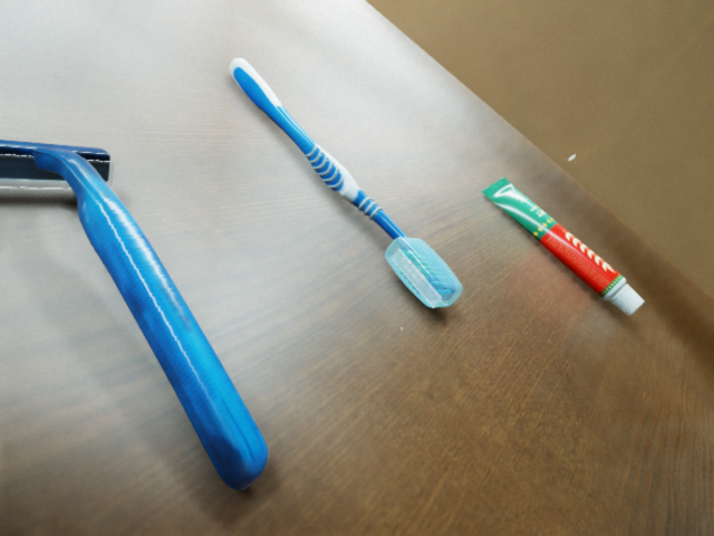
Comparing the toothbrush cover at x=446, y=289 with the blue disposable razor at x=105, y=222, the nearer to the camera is the blue disposable razor.
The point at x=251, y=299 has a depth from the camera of 20.5 centimetres.
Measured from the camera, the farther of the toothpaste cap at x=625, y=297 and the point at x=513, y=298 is the toothpaste cap at x=625, y=297.
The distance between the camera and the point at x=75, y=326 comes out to 15.4 centimetres.
